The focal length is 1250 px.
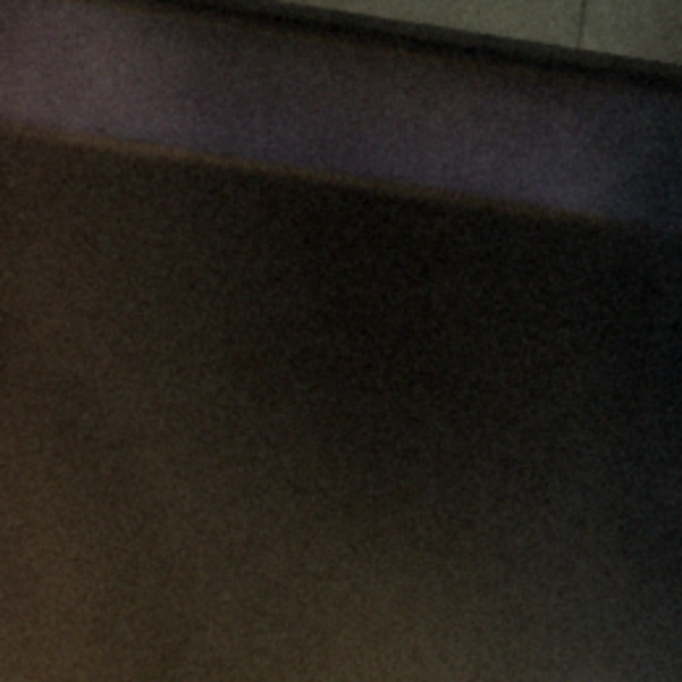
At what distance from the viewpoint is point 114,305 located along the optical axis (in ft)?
0.982

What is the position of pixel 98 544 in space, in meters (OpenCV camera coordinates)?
(-0.054, 0.046, 0.282)

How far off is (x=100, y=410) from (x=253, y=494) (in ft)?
0.133

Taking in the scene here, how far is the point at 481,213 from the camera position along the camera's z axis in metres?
0.306

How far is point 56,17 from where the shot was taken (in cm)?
30.8

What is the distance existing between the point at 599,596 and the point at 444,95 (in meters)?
0.124

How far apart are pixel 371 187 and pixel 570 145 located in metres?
0.050

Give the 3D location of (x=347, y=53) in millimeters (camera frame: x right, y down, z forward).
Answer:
(2, -69, 304)

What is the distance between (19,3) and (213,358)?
9.8 centimetres

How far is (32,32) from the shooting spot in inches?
12.18

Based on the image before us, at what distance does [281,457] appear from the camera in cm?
28.7

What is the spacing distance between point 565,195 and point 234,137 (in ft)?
0.269

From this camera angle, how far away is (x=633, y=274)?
0.301 meters

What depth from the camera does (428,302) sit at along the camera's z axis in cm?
29.9

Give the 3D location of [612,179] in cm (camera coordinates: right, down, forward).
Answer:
(6.6, -3.9, 30.3)

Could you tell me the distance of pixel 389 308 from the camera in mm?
298

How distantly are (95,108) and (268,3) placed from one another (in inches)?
1.99

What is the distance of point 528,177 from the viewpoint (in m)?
0.304
